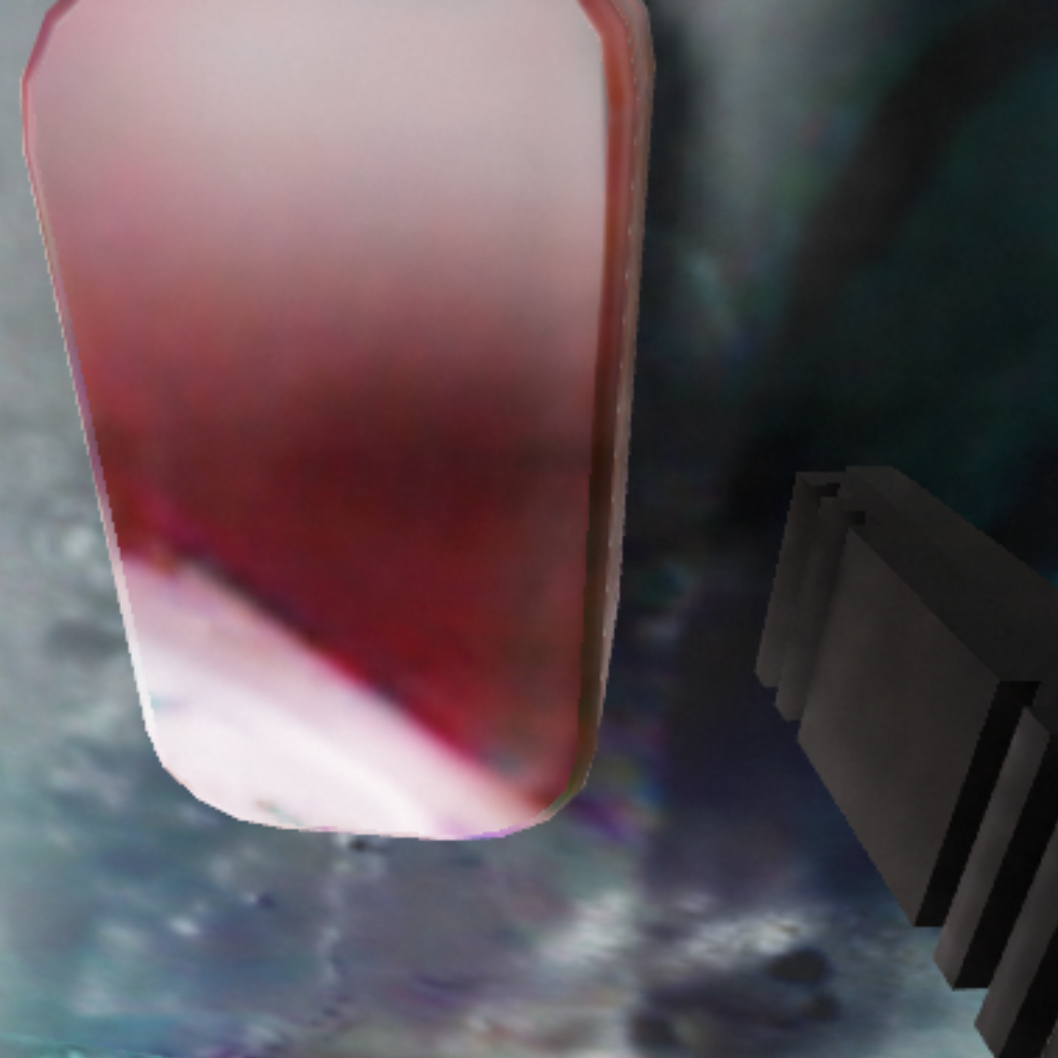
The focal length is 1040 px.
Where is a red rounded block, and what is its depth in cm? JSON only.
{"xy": [361, 604], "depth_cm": 9.3}
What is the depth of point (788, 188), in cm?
10.0
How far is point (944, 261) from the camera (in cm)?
10.1
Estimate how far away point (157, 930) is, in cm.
17.3
